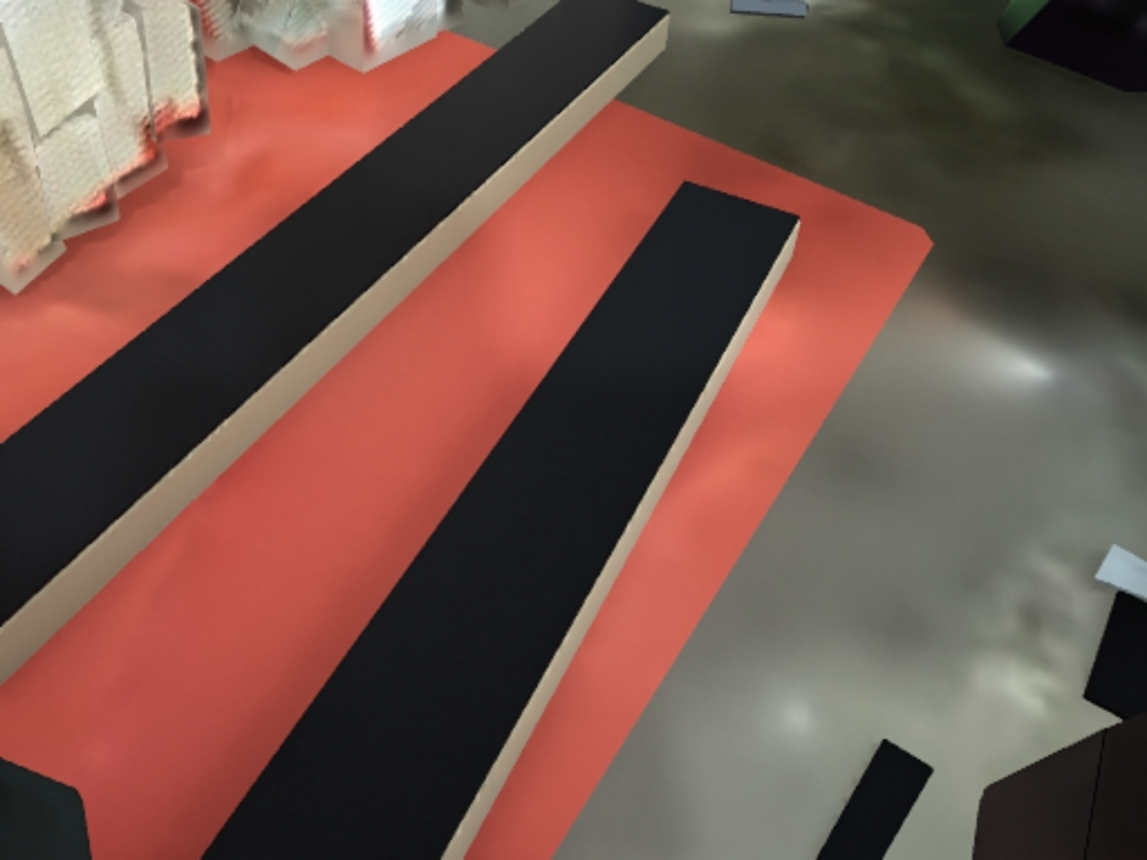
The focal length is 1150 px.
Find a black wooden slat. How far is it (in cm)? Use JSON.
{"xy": [372, 737], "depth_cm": 22.7}
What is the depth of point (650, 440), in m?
0.288
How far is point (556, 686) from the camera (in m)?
0.255
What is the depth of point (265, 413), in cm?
29.9
